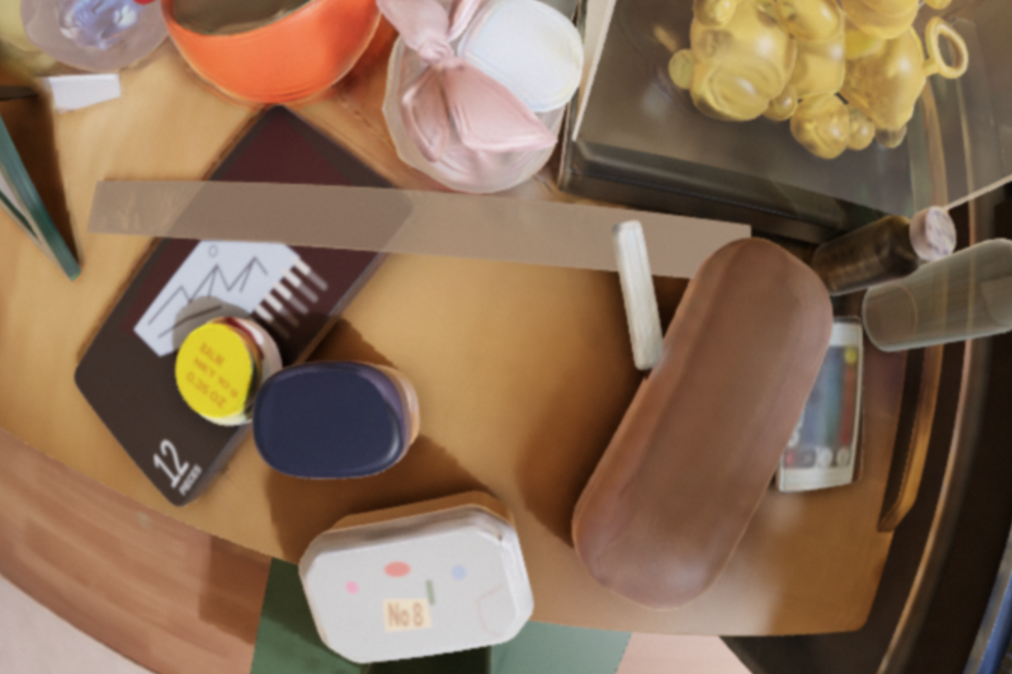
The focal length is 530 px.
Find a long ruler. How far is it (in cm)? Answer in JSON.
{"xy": [331, 211], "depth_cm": 23.6}
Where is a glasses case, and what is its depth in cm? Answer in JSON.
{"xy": [674, 454], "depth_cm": 18.1}
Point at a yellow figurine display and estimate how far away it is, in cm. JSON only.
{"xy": [730, 26], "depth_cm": 12.5}
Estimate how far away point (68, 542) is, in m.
1.037
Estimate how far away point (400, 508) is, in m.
0.219
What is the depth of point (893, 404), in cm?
21.3
